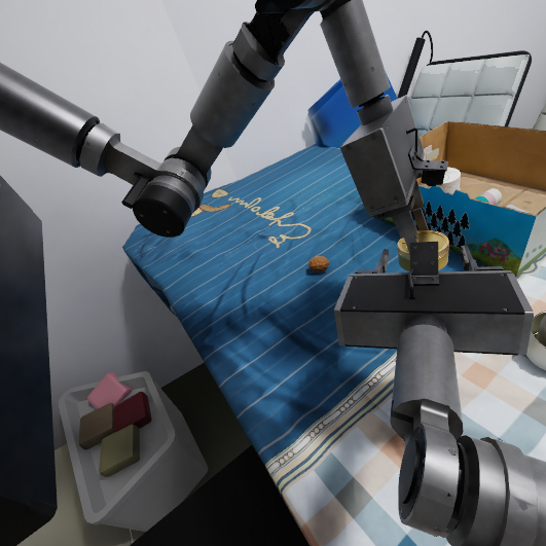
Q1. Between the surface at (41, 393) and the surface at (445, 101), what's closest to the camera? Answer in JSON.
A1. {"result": "surface at (41, 393)"}

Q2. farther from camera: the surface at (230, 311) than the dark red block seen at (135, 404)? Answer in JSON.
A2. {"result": false}

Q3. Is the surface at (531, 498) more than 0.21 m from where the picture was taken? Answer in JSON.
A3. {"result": false}

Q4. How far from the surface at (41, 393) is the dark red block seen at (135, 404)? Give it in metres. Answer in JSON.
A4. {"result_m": 1.129}

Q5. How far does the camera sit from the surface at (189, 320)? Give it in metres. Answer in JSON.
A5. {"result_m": 0.677}

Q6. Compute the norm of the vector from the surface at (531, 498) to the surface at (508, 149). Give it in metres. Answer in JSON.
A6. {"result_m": 0.728}

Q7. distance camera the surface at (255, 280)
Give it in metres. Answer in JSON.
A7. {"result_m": 0.707}

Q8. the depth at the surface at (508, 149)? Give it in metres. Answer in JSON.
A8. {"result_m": 0.642}

